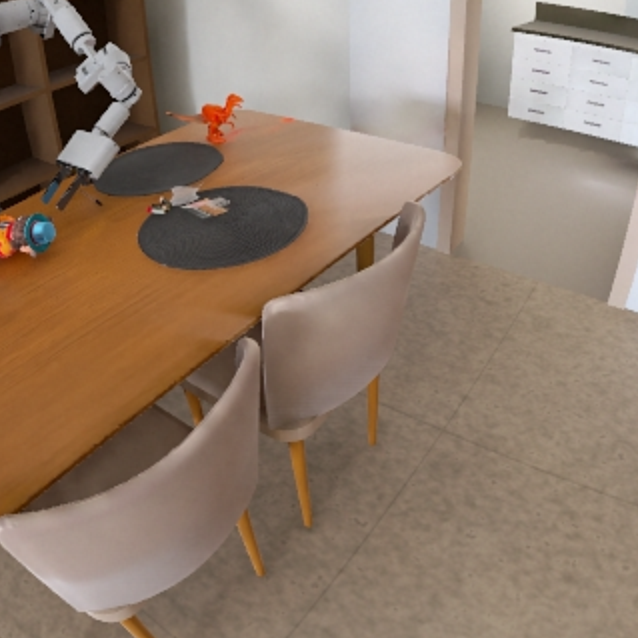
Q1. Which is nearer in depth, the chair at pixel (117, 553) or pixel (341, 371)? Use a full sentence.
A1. Comparing the chair at pixel (117, 553) and pixel (341, 371), the smaller distance from the camera belongs to the chair at pixel (117, 553).

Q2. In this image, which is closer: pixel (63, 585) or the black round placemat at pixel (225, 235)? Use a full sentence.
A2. In this photo, of pixel (63, 585) and the black round placemat at pixel (225, 235), the one closer to the camera is pixel (63, 585).

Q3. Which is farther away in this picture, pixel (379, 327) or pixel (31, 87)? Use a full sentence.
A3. Comparing pixel (31, 87) and pixel (379, 327), the more distant object is pixel (31, 87).

